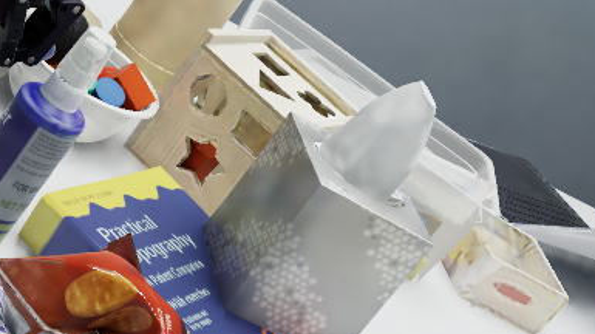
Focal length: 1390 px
Between the purple spray bottle at <40, 138> and the silver tissue box at <339, 254>, how far is it? (in inches) Tell me briefly. Around 10.4 inches, point to point.
The small wooden container or the red snack bag at <90, 316>, farther from camera? Tell me briefly. That's the small wooden container.
Edge to edge, how wide is the silver tissue box at <339, 254>? (in inches) Tell me briefly. 6.0 inches or so.
